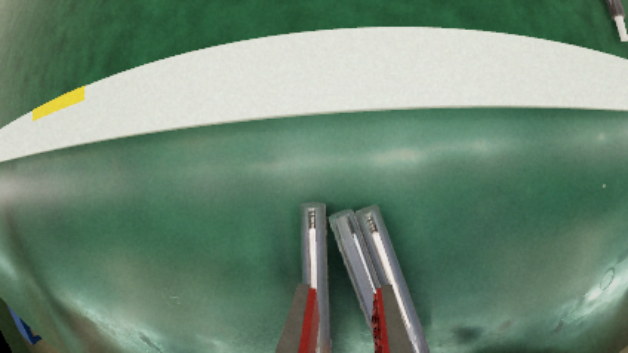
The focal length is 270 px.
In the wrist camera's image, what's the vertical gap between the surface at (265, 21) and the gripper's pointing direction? Up: 12.8 centimeters
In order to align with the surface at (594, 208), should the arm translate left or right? Right
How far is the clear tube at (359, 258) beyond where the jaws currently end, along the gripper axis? 3.0 centimeters
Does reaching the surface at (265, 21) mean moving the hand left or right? Left
